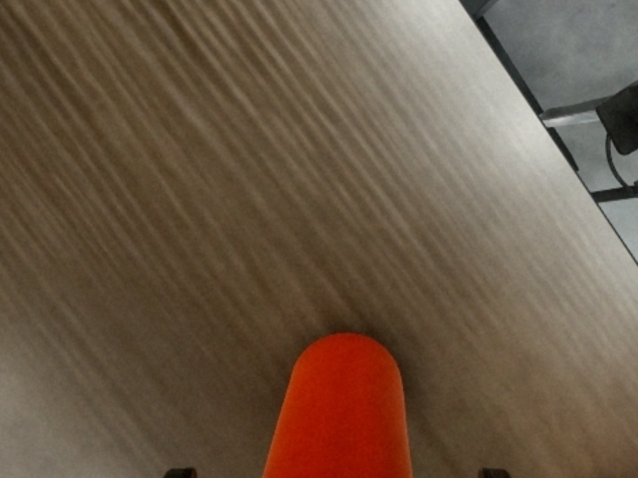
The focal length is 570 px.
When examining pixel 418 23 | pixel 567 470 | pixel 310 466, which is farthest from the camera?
pixel 567 470

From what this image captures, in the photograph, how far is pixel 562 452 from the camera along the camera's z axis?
0.185 metres

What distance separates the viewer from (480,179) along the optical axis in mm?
171

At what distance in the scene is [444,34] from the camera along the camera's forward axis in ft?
0.538

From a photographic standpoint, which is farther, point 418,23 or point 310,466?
point 418,23

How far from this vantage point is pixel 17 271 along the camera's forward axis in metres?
0.183

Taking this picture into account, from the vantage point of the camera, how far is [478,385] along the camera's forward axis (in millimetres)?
182

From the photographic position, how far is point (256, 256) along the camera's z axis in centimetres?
17.8

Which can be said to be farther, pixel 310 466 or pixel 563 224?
pixel 563 224

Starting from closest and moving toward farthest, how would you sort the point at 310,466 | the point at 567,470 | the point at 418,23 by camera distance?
the point at 310,466 → the point at 418,23 → the point at 567,470

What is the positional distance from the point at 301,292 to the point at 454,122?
0.229 ft

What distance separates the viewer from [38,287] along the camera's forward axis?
7.22 inches

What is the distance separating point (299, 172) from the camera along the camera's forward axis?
17.3 cm

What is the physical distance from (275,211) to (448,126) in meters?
0.058

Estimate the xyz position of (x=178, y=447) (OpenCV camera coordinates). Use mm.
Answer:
(-45, 66, 191)

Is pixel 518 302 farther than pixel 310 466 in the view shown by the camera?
Yes

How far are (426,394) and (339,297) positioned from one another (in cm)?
4.2

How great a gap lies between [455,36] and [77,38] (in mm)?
111

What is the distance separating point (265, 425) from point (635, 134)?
0.556 ft

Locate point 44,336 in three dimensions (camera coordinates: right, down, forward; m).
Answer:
(-0.086, 0.030, 0.186)

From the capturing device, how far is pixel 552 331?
17.8cm

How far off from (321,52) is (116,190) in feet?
0.245

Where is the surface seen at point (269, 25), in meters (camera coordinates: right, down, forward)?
(-0.014, -0.063, 0.166)
